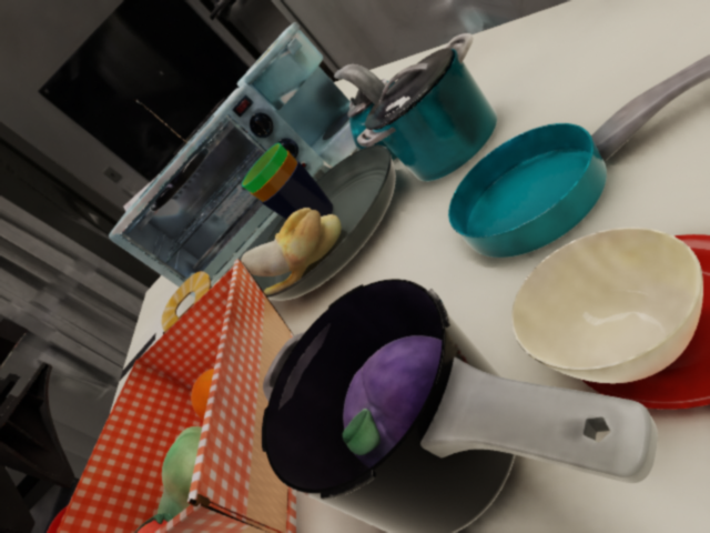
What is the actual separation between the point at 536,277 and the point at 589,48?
1.033 ft

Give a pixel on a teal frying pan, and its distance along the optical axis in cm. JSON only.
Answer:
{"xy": [528, 205], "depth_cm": 33.3}

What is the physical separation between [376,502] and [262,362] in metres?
0.208

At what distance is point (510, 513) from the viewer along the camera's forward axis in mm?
205

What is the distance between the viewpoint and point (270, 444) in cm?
22.3

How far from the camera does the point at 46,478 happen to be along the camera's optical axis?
1.251 ft

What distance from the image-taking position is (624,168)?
0.292 meters

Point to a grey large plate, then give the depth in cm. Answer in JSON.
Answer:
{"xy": [372, 166], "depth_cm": 60.4}

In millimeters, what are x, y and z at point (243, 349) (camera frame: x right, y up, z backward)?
(-89, -66, -349)

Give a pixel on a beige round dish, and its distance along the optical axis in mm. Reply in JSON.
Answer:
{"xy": [619, 298], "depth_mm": 224}

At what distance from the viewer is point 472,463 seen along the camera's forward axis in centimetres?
19.1

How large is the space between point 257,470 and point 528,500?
169mm

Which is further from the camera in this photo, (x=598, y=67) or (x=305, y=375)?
(x=598, y=67)

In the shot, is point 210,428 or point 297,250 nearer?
point 210,428

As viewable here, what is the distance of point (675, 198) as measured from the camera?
0.819ft

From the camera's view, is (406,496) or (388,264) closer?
(406,496)

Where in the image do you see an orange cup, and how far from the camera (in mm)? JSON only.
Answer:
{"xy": [279, 177], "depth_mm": 562}

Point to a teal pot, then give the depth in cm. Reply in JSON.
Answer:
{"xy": [458, 112], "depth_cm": 42.0}

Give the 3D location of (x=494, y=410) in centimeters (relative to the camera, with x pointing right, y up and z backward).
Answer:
(5.0, -5.2, -15.6)

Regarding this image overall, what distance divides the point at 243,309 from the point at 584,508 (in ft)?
0.946

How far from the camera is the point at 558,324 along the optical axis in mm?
230

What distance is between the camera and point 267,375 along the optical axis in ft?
0.874

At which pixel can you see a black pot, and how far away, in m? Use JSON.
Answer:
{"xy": [476, 435], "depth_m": 0.155}
